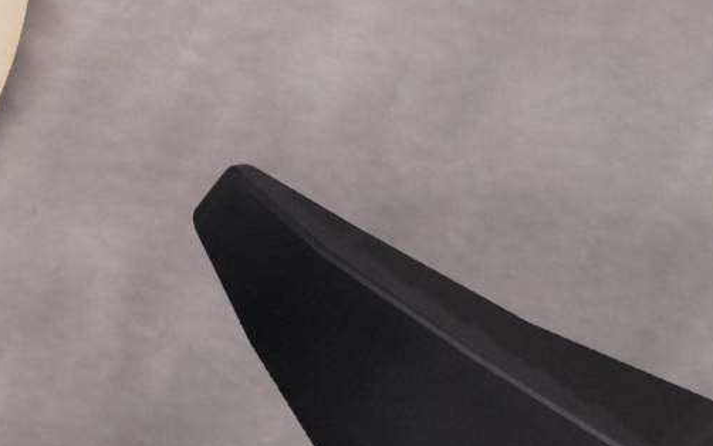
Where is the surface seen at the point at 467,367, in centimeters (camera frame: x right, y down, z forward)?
(1.2, 1.6, 38.8)

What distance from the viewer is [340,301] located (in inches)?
15.42

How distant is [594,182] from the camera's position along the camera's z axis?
22.56 inches

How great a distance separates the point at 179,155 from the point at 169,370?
0.115ft

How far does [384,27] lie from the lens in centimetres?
57.7

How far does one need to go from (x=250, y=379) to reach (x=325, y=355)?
6.38 inches

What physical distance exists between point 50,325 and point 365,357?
6.70 inches

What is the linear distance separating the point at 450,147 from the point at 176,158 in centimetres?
4.4

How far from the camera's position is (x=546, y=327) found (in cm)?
56.5

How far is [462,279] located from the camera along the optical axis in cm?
56.6

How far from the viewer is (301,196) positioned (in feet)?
1.29

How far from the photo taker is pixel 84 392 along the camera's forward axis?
1.819 ft

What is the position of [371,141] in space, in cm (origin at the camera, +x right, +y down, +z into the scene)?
(0.2, -1.3, 57.1)

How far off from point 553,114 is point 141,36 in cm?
6.7

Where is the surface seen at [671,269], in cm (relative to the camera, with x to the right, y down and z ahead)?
(5.0, 0.7, 57.0)

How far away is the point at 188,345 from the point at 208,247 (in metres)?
0.16

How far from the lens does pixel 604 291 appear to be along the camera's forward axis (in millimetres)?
568

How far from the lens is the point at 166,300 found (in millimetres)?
560
